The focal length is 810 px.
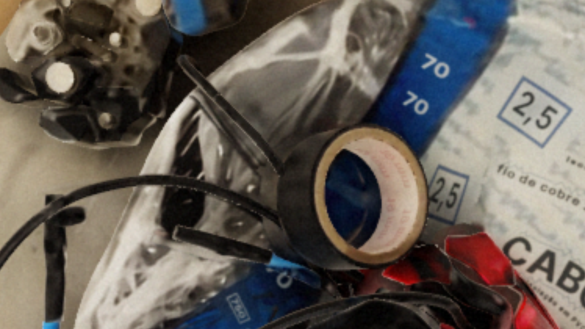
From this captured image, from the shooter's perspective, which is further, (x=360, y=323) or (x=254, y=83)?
(x=254, y=83)

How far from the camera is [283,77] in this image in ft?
0.775

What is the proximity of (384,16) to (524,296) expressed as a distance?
9.4cm

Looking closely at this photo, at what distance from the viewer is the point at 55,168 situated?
28.3 cm

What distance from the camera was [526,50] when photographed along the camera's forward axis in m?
0.238

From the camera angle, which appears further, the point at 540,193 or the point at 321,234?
the point at 540,193

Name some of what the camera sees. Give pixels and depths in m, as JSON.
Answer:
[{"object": "blue-handled wire stripper", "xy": [114, 80], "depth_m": 0.268}, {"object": "black electrical tape roll", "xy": [380, 249], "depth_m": 0.226}]

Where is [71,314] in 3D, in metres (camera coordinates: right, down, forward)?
(-0.072, 0.049, 0.272)

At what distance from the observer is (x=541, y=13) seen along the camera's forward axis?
0.237 meters

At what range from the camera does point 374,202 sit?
247mm

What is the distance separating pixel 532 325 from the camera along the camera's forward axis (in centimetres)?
23.0

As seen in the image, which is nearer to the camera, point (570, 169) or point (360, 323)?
point (360, 323)

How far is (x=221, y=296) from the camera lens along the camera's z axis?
24.0 cm

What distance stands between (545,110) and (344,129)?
0.066 meters

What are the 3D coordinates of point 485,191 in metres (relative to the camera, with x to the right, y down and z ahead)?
(0.060, 0.008, 0.246)

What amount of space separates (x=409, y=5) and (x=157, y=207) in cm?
9.5

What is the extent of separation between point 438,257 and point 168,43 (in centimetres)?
11.0

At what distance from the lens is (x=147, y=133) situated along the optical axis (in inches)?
11.05
